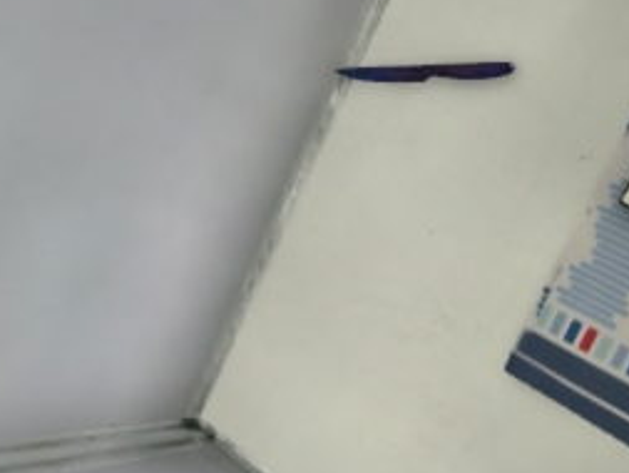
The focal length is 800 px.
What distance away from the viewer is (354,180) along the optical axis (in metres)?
0.96

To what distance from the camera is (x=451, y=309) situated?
2.897 feet

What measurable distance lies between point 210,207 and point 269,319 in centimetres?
16.1

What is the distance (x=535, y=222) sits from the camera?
2.776 ft

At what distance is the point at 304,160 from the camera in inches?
40.98

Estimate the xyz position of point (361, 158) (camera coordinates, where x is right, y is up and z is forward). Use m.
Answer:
(0.055, 0.094, 0.961)

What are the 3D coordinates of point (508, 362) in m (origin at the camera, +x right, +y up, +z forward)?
(0.200, -0.130, 0.843)

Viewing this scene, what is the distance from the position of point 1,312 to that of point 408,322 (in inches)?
17.11

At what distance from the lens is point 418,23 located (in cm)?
94.1

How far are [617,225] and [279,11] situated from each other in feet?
1.40

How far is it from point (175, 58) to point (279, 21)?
0.16 meters

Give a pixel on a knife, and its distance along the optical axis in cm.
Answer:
[441, 70], 91.1 cm

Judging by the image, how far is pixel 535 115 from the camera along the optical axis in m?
0.86

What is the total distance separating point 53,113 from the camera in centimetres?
72.7

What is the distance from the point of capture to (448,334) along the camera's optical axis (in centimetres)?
88.1
